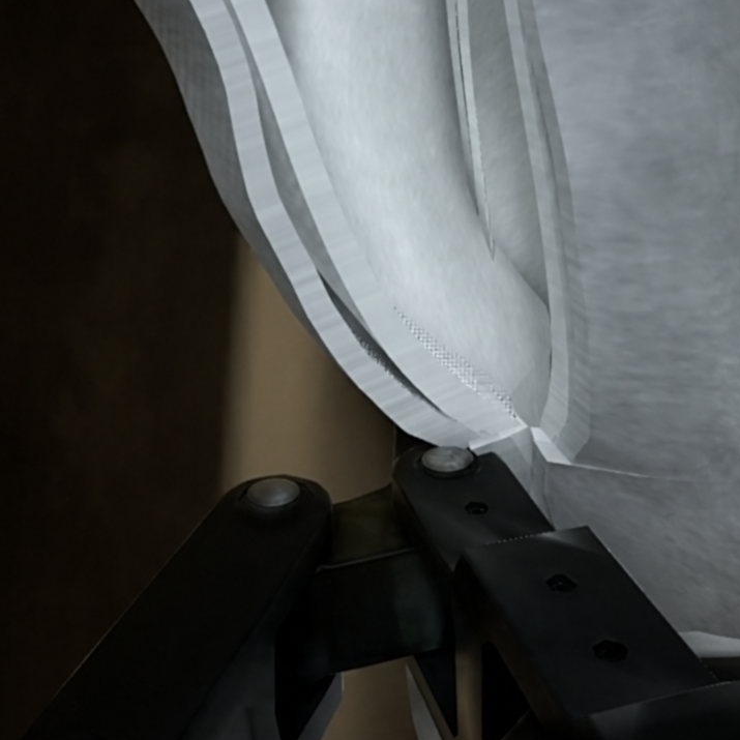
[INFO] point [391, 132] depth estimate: 14 cm
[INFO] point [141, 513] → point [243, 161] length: 17 cm
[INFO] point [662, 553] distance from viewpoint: 12 cm
